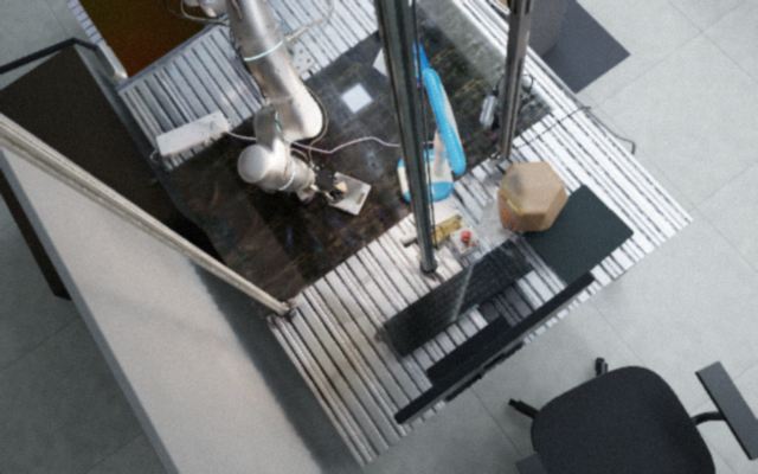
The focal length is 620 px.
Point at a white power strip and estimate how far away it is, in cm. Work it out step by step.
Location: (179, 141)
Edge pixels: (159, 149), (229, 119)
Apparent size = √((229 - 159)² + (149 - 119)²) = 76 px
Physical size ≈ 25.0 cm
Distance from the camera = focal length · physical size / apparent size = 620 · 25.0 / 76 = 203.9 cm
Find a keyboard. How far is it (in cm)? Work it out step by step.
Location: (416, 320)
Edge pixels: (392, 341), (521, 254)
Apparent size = √((521 - 392)² + (341 - 254)²) = 156 px
Physical size ≈ 45.6 cm
Distance from the camera = focal length · physical size / apparent size = 620 · 45.6 / 156 = 181.2 cm
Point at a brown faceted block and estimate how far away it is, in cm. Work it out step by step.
Location: (532, 194)
Edge pixels: (532, 162), (532, 231)
Apparent size = 231 - 162 = 69 px
Physical size ≈ 20.0 cm
Distance from the camera = focal length · physical size / apparent size = 620 · 20.0 / 69 = 179.7 cm
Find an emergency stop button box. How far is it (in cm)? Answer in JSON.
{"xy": [467, 239], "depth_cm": 176.8}
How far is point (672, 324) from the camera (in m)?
2.46
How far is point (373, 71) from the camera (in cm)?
207.7
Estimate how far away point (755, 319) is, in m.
2.43
